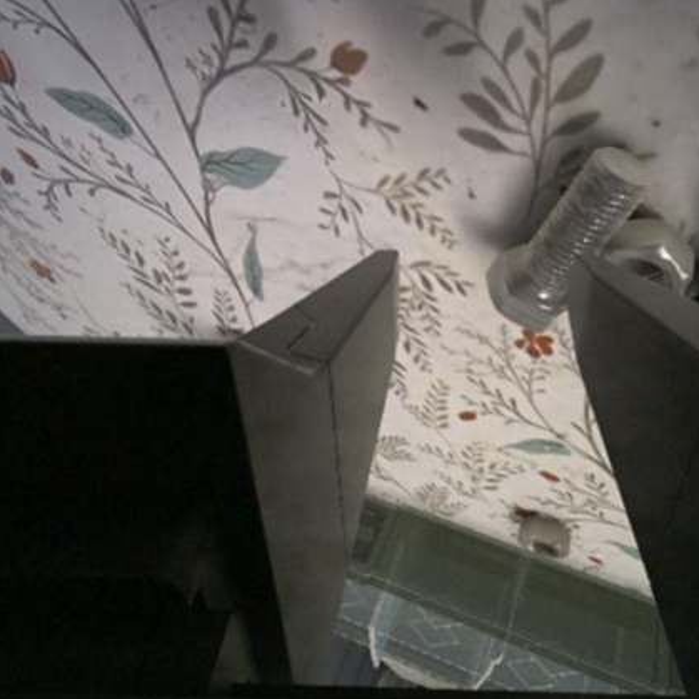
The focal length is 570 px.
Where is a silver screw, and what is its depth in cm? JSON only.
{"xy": [534, 274], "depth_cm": 14.9}
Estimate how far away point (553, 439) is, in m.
0.24
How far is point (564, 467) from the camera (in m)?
0.25
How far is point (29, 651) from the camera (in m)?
0.04
